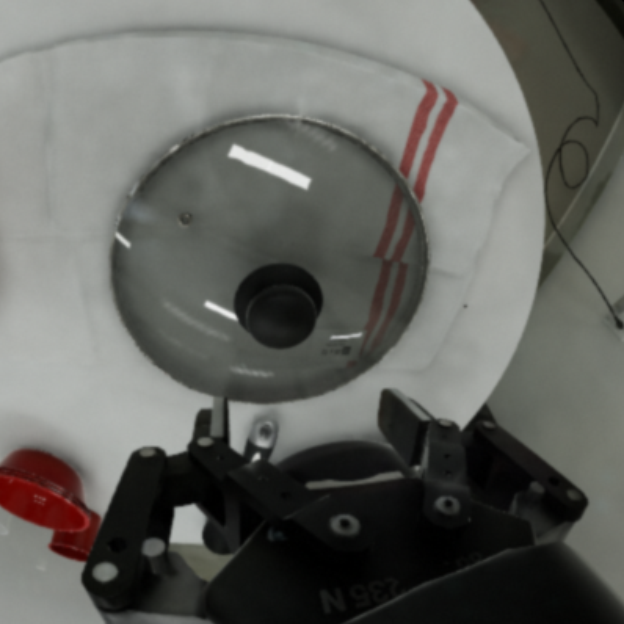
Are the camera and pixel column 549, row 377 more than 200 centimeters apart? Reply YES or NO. NO
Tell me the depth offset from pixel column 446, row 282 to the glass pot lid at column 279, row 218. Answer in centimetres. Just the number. -8.8
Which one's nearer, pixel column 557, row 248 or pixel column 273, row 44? pixel column 273, row 44
